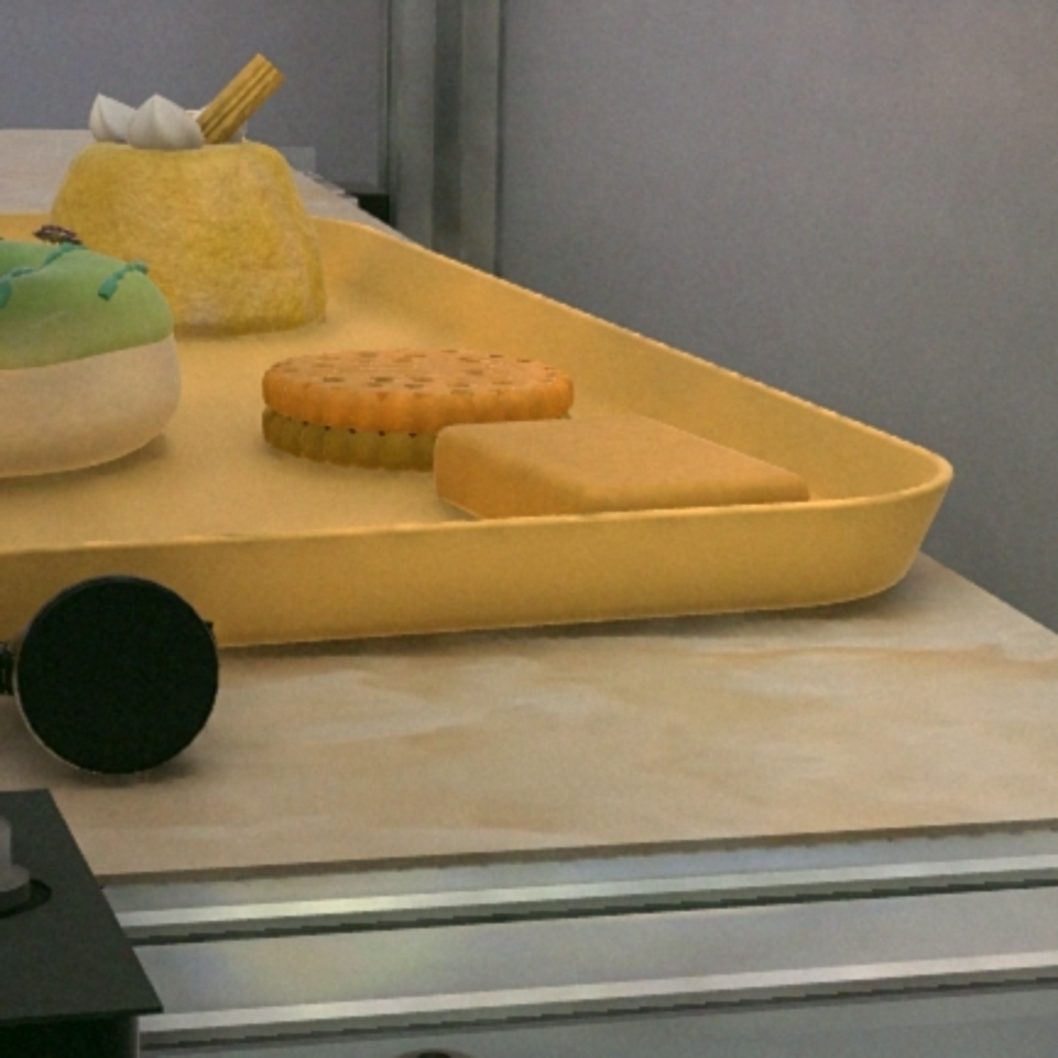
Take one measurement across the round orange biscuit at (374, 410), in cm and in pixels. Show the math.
True span ≈ 4.7 cm
Edges: (264, 410), (567, 410)
Apparent span = 567 − 264 = 303 px
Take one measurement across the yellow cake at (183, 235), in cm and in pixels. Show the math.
True span ≈ 4.6 cm
Edges: (154, 95), (205, 335)
Apparent span = √((205 − 154)² + (335 − 95)²) = 245 px
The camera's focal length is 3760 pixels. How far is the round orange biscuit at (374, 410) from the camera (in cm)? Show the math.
Depth = focal length × true span ÷ apparent span = 3760 × 4.7 ÷ 303 = 58.3 cm
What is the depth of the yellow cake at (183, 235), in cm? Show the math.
Depth = focal length × true span ÷ apparent span = 3760 × 4.6 ÷ 245 = 70.6 cm
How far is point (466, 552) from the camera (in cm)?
47.0
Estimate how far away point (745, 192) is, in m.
0.876
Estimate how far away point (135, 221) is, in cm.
68.3
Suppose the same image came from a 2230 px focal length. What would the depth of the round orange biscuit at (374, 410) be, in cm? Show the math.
Depth = focal length × true span ÷ apparent span = 2230 × 4.7 ÷ 303 = 34.6 cm
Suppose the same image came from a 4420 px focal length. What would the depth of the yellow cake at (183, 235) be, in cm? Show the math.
Depth = focal length × true span ÷ apparent span = 4420 × 4.6 ÷ 245 = 83.0 cm
